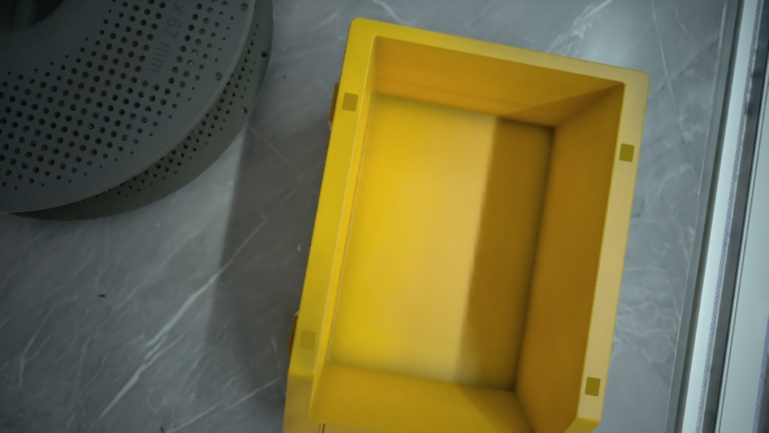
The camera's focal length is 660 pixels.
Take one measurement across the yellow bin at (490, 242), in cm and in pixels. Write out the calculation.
Real span: about 12.1 cm
Edges: (314, 224), (622, 268)
Span in pixels = sqrt((622 - 314)^2 + (268 - 224)^2) = 311 px
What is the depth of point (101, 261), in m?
0.322
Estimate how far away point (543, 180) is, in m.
0.334
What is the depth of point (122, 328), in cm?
32.0
